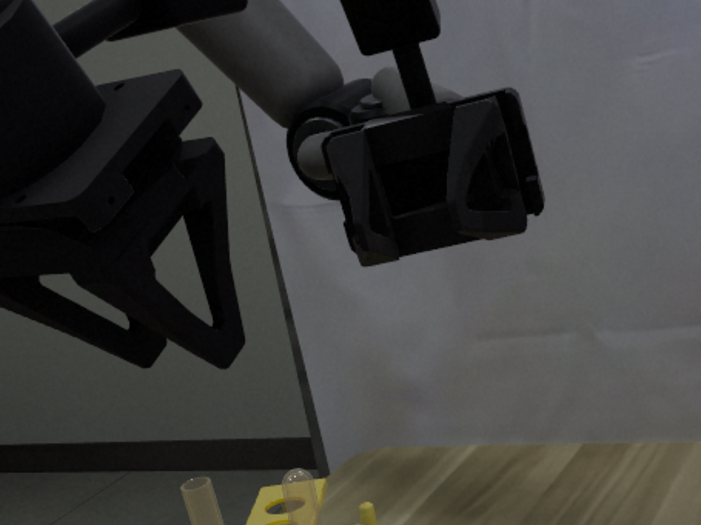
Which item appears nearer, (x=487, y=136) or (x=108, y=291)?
(x=108, y=291)

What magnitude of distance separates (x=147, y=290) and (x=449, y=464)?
0.599 m

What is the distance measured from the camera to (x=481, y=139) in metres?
0.633

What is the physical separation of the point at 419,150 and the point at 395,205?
4.4 cm

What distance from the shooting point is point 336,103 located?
31.96 inches

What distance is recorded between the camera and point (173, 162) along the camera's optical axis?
1.510ft

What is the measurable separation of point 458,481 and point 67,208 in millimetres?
606

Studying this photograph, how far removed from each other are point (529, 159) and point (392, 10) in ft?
0.331

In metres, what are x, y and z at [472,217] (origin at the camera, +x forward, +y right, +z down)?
(0.614, 0.055, -0.020)

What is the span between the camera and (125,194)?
1.362 ft

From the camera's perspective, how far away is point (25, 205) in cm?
41.7

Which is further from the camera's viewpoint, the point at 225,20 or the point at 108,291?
the point at 225,20

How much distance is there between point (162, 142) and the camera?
1.502 feet

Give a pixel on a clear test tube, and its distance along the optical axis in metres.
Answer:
[201, 493], 0.589 metres

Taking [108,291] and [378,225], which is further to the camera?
[378,225]

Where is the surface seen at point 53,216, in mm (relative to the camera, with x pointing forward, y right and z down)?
(413, -91, -14)

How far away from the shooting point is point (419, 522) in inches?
35.60

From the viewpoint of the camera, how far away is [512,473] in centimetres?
96.0
